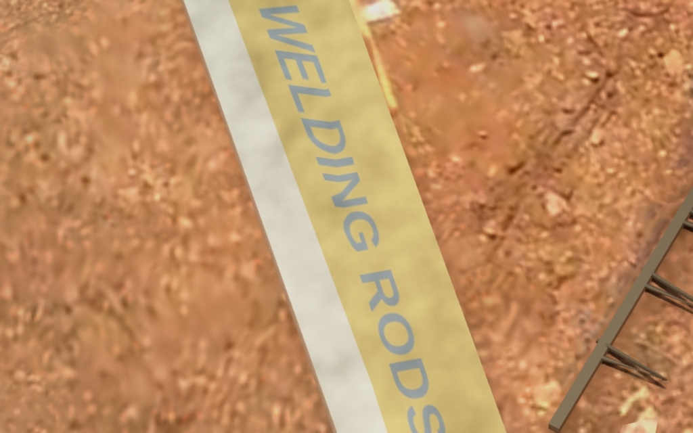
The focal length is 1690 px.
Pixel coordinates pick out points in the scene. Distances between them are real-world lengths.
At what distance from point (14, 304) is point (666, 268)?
299 millimetres

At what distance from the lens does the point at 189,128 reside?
0.827 meters

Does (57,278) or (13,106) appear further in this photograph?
(13,106)

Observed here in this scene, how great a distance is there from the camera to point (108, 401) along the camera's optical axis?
2.466 ft

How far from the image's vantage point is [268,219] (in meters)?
0.758

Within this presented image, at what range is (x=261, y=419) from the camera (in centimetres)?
74.0

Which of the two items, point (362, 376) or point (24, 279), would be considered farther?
point (24, 279)

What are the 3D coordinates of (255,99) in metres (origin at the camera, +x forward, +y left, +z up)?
(0.794, 0.043, 0.055)

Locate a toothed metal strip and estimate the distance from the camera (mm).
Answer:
(669,235), 764 mm

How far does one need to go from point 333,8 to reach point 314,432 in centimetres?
21.2

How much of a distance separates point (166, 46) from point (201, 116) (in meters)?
0.049

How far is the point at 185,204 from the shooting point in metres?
0.803

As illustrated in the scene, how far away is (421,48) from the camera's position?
0.840m

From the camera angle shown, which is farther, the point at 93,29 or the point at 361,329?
the point at 93,29

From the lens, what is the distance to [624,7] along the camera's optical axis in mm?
842

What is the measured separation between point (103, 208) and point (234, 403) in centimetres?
12.4

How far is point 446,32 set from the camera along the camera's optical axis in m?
0.844

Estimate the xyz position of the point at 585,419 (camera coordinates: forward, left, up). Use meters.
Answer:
(0.727, -0.103, -0.087)
